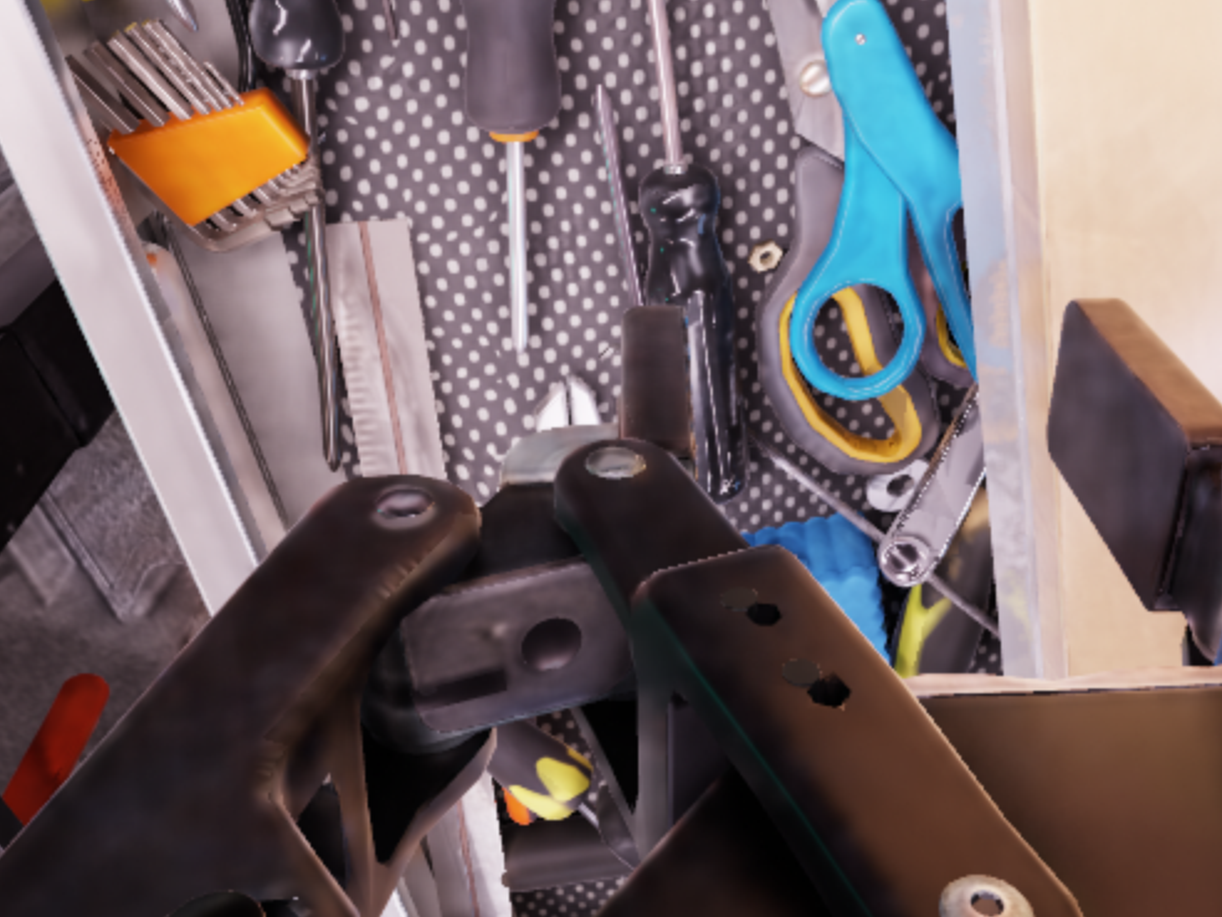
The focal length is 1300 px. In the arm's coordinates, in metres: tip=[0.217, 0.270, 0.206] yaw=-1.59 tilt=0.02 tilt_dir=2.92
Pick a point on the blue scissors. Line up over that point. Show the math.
Blue scissors: at (875, 80)
Going straight down, the gripper lands at: (743, 47)
Gap right in the picture ≈ 0.031 m
Gap up in the picture ≈ -0.003 m
Picture right, in the arm's axes = (cos(yaw), sin(yaw)) = (cos(-1.59), sin(-1.59)) = (-0.019, -1.000)
Picture up, in the arm's axes = (-sin(yaw), cos(yaw)) = (1.000, -0.019)
Move = gap right * picture right + gap up * picture up = 0.031 * (-0.019, -1.000) + (-0.003) * (1.000, -0.019) = (-0.004, -0.031) m
New position = tip + move = (0.217, 0.270) + (-0.004, -0.031) = (0.213, 0.239) m
Distance to move = sqrt((-0.004)^2 + (-0.031)^2) = 0.031 m
Lined up to begin with (within 0.02 m)? 0.031 >= 0.02, so no
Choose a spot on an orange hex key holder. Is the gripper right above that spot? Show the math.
Orange hex key holder: at (262, 130)
Going straight down, the gripper lands at: (743, 47)
Gap right in the picture ≈ -0.116 m
Gap up in the picture ≈ -0.015 m
Picture right, in the arm's axes = (cos(yaw), sin(yaw)) = (cos(-1.59), sin(-1.59)) = (-0.019, -1.000)
Picture up, in the arm's axes = (-sin(yaw), cos(yaw)) = (1.000, -0.019)
Move = gap right * picture right + gap up * picture up = -0.116 * (-0.019, -1.000) + (-0.015) * (1.000, -0.019) = (-0.013, 0.116) m
New position = tip + move = (0.217, 0.270) + (-0.013, 0.116) = (0.204, 0.386) m
Distance to move = sqrt((-0.013)^2 + 0.116^2) = 0.117 m
Lined up (within 0.02 m)? 0.117 >= 0.02, so no
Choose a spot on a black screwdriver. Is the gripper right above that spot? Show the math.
Black screwdriver: at (686, 237)
Going straight down, the gripper lands at: (743, 47)
Gap right in the picture ≈ -0.015 m
Gap up in the picture ≈ -0.042 m
Picture right, in the arm's axes = (cos(yaw), sin(yaw)) = (cos(-1.59), sin(-1.59)) = (-0.019, -1.000)
Picture up, in the arm's axes = (-sin(yaw), cos(yaw)) = (1.000, -0.019)
Move = gap right * picture right + gap up * picture up = -0.015 * (-0.019, -1.000) + (-0.042) * (1.000, -0.019) = (-0.042, 0.016) m
New position = tip + move = (0.217, 0.270) + (-0.042, 0.016) = (0.175, 0.286) m
Distance to move = sqrt((-0.042)^2 + 0.016^2) = 0.045 m
Lined up (within 0.02 m)? 0.045 >= 0.02, so no
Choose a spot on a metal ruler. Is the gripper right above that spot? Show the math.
Metal ruler: at (381, 433)
Going straight down, the gripper lands at: (743, 47)
Gap right in the picture ≈ -0.100 m
Gap up in the picture ≈ -0.105 m
Picture right, in the arm's axes = (cos(yaw), sin(yaw)) = (cos(-1.59), sin(-1.59)) = (-0.019, -1.000)
Picture up, in the arm's axes = (-sin(yaw), cos(yaw)) = (1.000, -0.019)
Move = gap right * picture right + gap up * picture up = -0.100 * (-0.019, -1.000) + (-0.105) * (1.000, -0.019) = (-0.103, 0.102) m
New position = tip + move = (0.217, 0.270) + (-0.103, 0.102) = (0.114, 0.372) m
Distance to move = sqrt((-0.103)^2 + 0.102^2) = 0.145 m
Lined up (within 0.02 m)? 0.145 >= 0.02, so no
